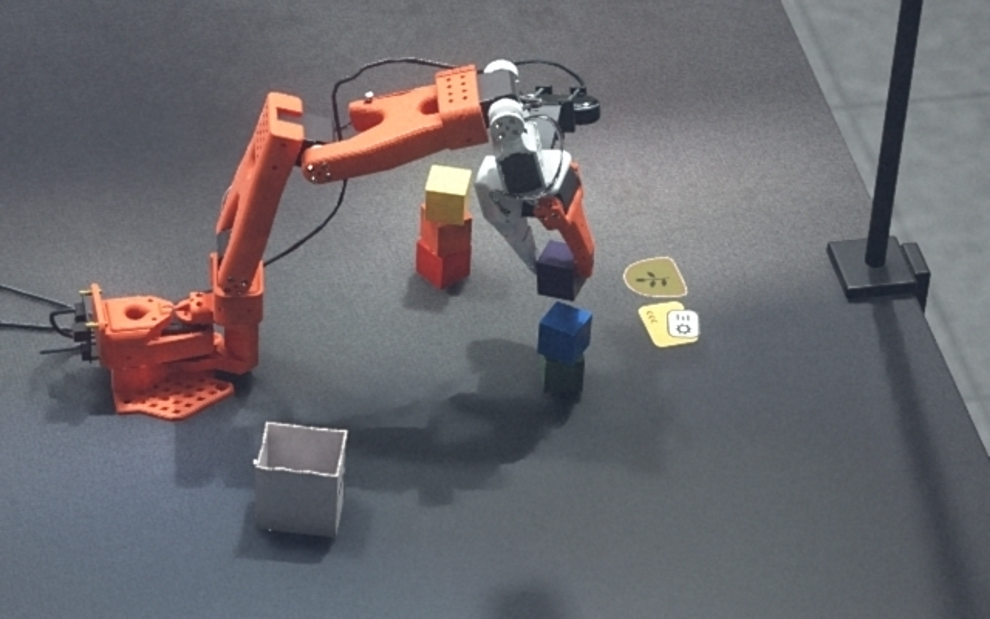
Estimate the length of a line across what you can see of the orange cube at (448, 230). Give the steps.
Real size ≈ 3.9 cm
Opposite edges: (420, 229), (471, 232)
Size in pixels = √((471 - 420)² + (232 - 229)²) = 51 px
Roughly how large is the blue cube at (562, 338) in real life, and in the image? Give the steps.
Real size ≈ 3.9 cm
Opposite edges: (555, 358), (573, 308)
Size in pixels = √((573 - 555)² + (358 - 308)²) = 53 px
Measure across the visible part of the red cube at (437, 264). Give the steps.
Real size ≈ 4.1 cm
Opposite edges: (416, 262), (470, 268)
Size in pixels = √((470 - 416)² + (268 - 262)²) = 54 px
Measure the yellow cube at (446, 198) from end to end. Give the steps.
Real size ≈ 4.1 cm
Opposite edges: (443, 222), (451, 168)
Size in pixels = √((451 - 443)² + (222 - 168)²) = 55 px
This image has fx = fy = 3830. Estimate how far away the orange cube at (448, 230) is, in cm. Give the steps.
Depth = focal length × real size / size in pixels = 3830 × 3.9 / 51 = 292.9 cm
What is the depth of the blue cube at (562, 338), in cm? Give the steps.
Depth = focal length × real size / size in pixels = 3830 × 3.9 / 53 = 281.8 cm
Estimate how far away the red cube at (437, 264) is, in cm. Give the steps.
Depth = focal length × real size / size in pixels = 3830 × 4.1 / 54 = 290.8 cm
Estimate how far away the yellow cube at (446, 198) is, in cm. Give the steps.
Depth = focal length × real size / size in pixels = 3830 × 4.1 / 55 = 285.5 cm
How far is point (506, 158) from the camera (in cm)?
266.3
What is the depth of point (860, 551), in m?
2.695
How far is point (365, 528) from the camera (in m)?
2.689
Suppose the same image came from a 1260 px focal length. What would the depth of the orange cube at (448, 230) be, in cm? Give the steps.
Depth = focal length × real size / size in pixels = 1260 × 3.9 / 51 = 96.4 cm
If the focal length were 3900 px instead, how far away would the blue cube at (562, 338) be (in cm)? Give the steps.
Depth = focal length × real size / size in pixels = 3900 × 3.9 / 53 = 287.0 cm
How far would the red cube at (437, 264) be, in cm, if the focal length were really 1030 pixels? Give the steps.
Depth = focal length × real size / size in pixels = 1030 × 4.1 / 54 = 78.2 cm
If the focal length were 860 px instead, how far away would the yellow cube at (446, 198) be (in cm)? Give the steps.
Depth = focal length × real size / size in pixels = 860 × 4.1 / 55 = 64.1 cm
